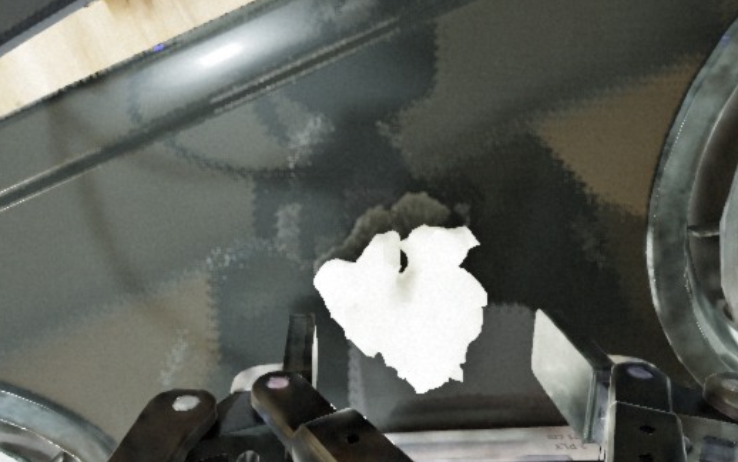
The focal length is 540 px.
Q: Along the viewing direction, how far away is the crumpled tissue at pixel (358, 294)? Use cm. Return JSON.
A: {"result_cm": 18.8}
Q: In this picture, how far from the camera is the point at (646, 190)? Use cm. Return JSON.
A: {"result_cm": 21.6}
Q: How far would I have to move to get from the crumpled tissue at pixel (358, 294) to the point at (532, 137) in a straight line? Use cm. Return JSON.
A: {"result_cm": 9.0}
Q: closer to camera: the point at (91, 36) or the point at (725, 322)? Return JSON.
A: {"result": "point at (725, 322)"}
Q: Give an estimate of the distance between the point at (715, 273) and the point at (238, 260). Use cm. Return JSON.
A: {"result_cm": 22.4}
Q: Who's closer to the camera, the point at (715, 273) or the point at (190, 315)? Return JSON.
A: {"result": "point at (190, 315)"}
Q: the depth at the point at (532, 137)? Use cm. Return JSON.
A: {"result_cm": 20.6}
